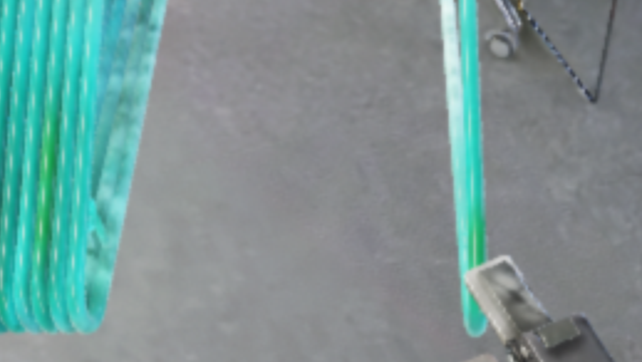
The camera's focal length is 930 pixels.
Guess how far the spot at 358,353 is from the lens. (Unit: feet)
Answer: 6.6 feet.
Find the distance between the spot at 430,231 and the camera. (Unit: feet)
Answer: 7.3 feet.
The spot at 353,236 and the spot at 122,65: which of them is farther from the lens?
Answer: The spot at 353,236.
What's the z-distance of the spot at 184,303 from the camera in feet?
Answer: 7.0 feet.
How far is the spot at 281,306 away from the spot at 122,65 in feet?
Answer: 5.1 feet.
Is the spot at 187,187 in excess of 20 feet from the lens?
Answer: No.
